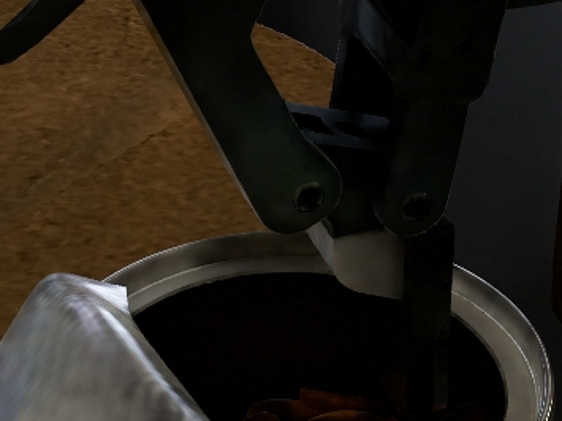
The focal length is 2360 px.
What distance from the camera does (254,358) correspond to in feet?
1.44

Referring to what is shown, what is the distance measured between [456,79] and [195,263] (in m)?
0.08

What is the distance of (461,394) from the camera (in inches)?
16.82

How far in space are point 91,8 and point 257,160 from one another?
26.5cm

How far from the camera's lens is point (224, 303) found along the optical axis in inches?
16.95

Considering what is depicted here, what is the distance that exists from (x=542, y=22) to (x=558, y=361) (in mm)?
154

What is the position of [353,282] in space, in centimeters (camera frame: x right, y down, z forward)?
(1.2, 1.2, 38.4)

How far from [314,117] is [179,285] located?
0.05m

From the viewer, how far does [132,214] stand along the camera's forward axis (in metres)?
0.53

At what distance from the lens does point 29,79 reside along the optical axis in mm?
582

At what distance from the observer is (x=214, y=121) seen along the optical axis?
351 millimetres

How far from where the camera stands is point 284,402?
425mm

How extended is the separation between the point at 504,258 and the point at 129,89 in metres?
0.11

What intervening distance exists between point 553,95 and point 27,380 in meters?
0.25

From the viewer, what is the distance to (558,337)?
508mm

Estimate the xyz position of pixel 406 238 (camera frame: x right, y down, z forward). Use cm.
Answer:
(2.0, 0.4, 38.2)

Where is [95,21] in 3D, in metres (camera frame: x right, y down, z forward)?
(-0.048, -0.049, 0.608)

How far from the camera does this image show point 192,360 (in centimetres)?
43.4
